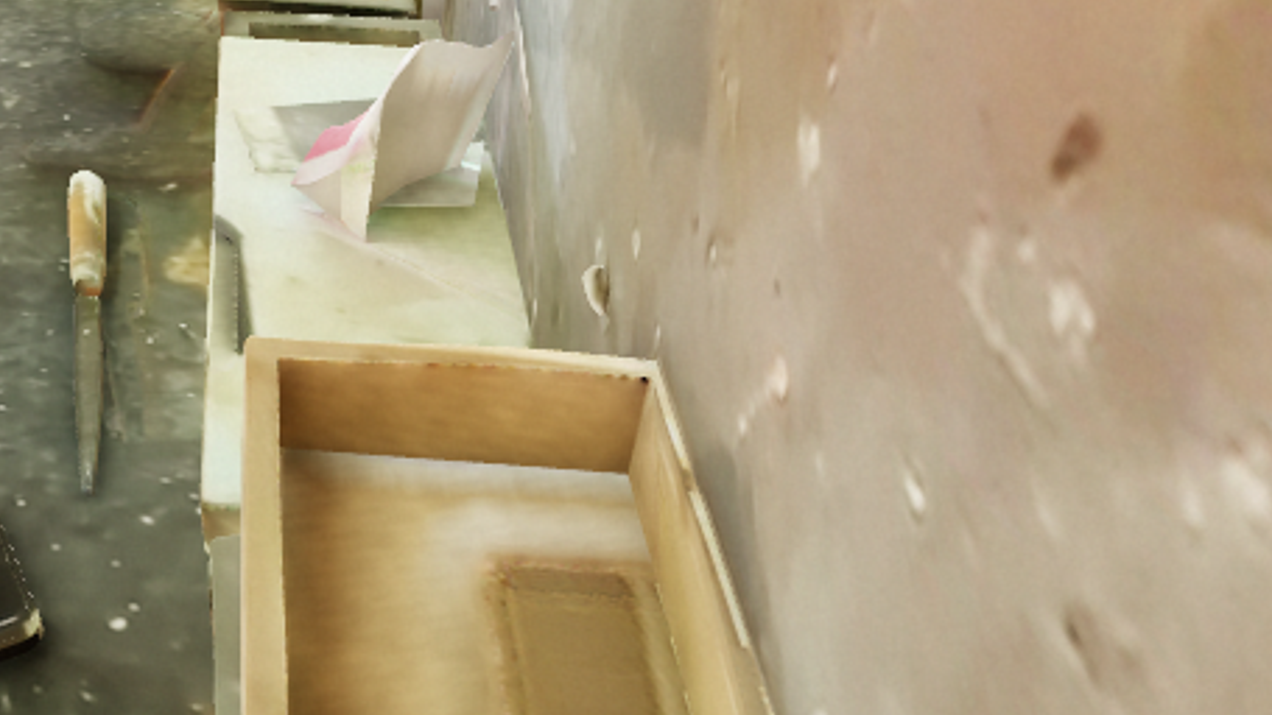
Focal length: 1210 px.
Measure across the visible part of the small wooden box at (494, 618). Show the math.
Real size ≈ 10.3 cm
Opposite edges: (240, 607), (743, 629)
Size in pixels = sqrt((743 - 240)^2 + (629 - 607)^2) = 503 px
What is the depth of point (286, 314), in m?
0.45
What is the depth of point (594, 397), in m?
0.31
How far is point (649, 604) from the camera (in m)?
0.30
